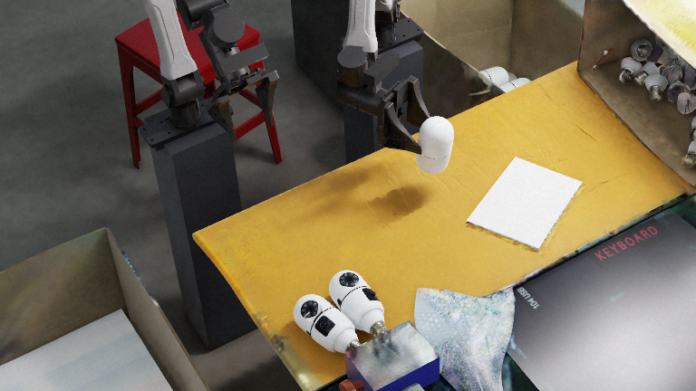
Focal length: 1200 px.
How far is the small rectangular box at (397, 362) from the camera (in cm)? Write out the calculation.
Physical span ~ 13.8 cm
Endpoints: (361, 381), (431, 345)
Span in the image = sqrt((431 - 361)**2 + (381 - 345)**2) = 79 px
Distance from the camera = focal length * physical span / span in the image = 1200 * 13.8 / 79 = 209.6 cm
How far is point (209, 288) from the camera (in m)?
2.862
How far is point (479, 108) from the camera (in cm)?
259.5
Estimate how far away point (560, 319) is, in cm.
218.6
